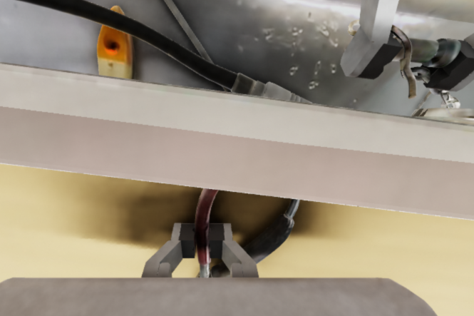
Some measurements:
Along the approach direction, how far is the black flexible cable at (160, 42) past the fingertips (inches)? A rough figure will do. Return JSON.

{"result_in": 4}

